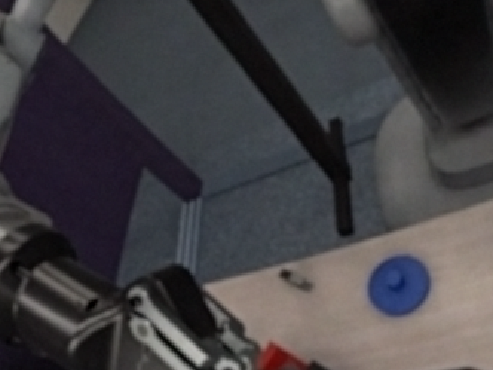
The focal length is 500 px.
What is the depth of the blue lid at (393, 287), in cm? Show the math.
Physical span ≈ 6.9 cm
Opposite edges: (369, 300), (427, 271)
Span in pixels = √((427 - 369)² + (300 - 271)²) = 65 px
Distance = focal length × physical span / span in pixels = 500 × 6.9 / 65 = 53.1 cm
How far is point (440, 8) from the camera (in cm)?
60.9
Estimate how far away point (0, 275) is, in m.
0.194
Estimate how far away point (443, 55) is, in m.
0.696
